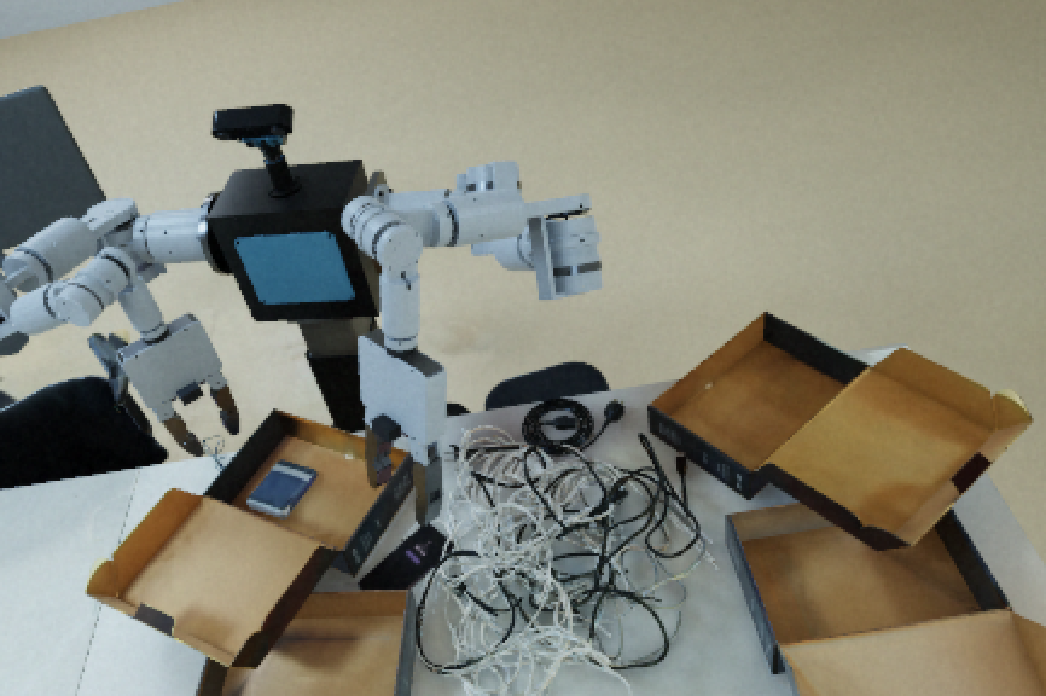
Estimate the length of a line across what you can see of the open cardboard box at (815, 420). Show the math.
True size ≈ 53.0 cm
Edges: (691, 372), (975, 482)
Size in the image = √((975 - 691)² + (482 - 372)²) = 305 px
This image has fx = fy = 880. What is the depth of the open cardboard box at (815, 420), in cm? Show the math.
Depth = focal length · true size / size in the image = 880 · 53.0 / 305 = 152.9 cm
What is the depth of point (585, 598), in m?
1.378
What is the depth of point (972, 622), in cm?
125.4
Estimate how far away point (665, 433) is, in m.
1.657
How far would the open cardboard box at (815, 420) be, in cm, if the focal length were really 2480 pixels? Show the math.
Depth = focal length · true size / size in the image = 2480 · 53.0 / 305 = 431.0 cm
